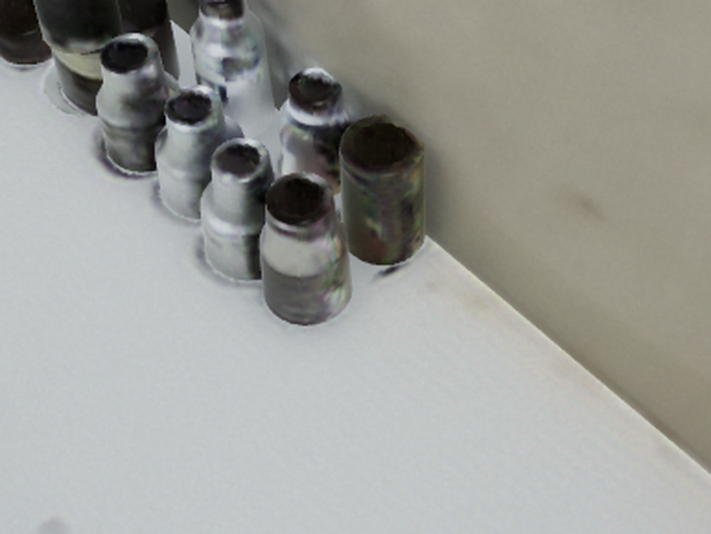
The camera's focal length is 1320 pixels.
### please estimate depth for the brown socket at (398,234)
Answer in a sentence.
It's about 34.7cm away.

### What's the metal socket at (304,249)'s width? Tell me briefly.
Approximately 2.2cm.

### How far does the metal socket at (304,249) lie from the point of view of this shot? Tell me briefly.
32.5cm from the camera.

